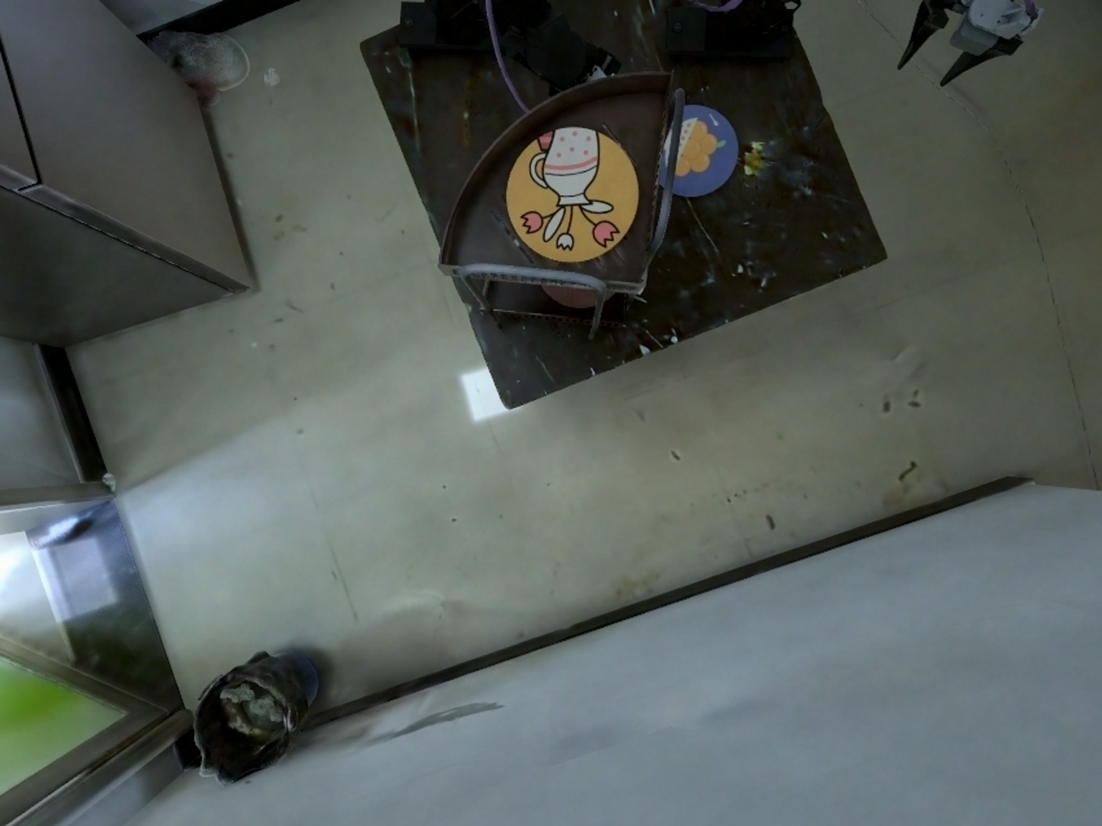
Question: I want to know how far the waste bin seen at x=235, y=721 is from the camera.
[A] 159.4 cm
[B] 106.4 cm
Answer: [A]

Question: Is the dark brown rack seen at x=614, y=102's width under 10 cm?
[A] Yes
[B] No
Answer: [B]

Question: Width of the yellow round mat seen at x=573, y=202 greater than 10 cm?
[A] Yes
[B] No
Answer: [A]

